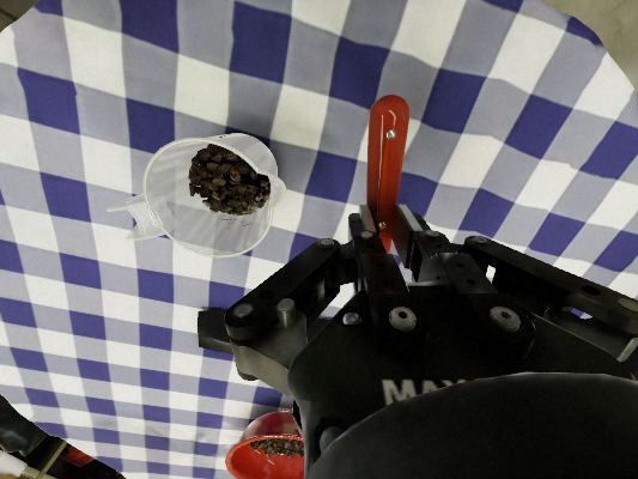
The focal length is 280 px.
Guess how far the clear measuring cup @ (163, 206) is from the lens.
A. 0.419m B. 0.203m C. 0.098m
B
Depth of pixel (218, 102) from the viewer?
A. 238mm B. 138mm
A
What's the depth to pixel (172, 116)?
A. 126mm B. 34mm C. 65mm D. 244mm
D
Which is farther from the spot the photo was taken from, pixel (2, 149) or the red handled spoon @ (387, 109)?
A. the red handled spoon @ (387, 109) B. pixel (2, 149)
B
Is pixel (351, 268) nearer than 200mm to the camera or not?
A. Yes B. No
A
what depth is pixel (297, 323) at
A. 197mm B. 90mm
B
